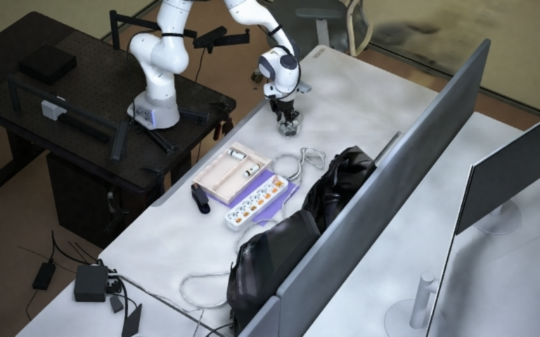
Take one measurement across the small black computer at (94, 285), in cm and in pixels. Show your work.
Real size: about 13.5 cm
Edges: (94, 265), (94, 301)
Size in pixels = 301 - 265 = 36 px
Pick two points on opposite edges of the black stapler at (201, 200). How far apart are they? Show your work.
Real size: about 13.7 cm
Edges: (192, 183), (208, 213)
Size in pixels = sqrt((208 - 192)^2 + (213 - 183)^2) = 34 px
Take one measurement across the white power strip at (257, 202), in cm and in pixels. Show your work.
Real size: about 8.2 cm
Edges: (250, 193), (263, 209)
Size in pixels = sqrt((263 - 250)^2 + (209 - 193)^2) = 21 px
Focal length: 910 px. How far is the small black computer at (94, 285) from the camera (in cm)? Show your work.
Depth = focal length * real size / size in pixels = 910 * 13.5 / 36 = 341.2 cm
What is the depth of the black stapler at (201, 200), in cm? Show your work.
Depth = focal length * real size / size in pixels = 910 * 13.7 / 34 = 366.7 cm
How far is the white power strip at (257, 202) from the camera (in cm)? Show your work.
Depth = focal length * real size / size in pixels = 910 * 8.2 / 21 = 355.3 cm
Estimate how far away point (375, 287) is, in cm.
328.6
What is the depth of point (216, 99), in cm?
394.9
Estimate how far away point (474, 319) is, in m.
3.201
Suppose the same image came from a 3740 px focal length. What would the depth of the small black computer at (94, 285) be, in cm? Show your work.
Depth = focal length * real size / size in pixels = 3740 * 13.5 / 36 = 1402.5 cm
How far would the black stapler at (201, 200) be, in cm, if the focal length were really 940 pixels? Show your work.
Depth = focal length * real size / size in pixels = 940 * 13.7 / 34 = 378.8 cm
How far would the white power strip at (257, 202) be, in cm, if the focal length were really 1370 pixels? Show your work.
Depth = focal length * real size / size in pixels = 1370 * 8.2 / 21 = 535.0 cm
